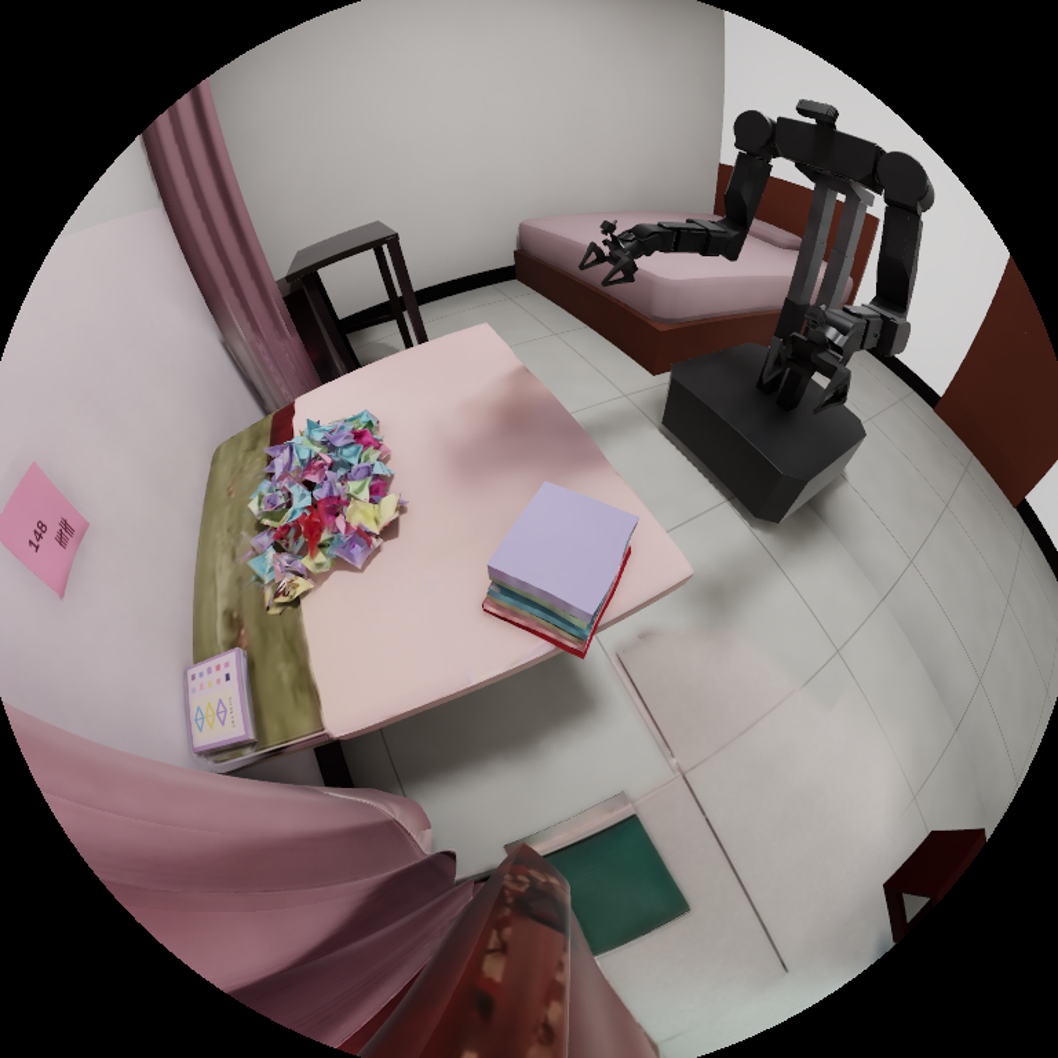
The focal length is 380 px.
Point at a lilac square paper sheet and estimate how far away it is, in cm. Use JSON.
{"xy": [586, 555], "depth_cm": 43.3}
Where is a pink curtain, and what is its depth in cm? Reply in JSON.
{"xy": [244, 295], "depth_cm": 82.8}
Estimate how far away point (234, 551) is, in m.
0.572
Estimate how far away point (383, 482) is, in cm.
58.3
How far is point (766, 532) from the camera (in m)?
1.067
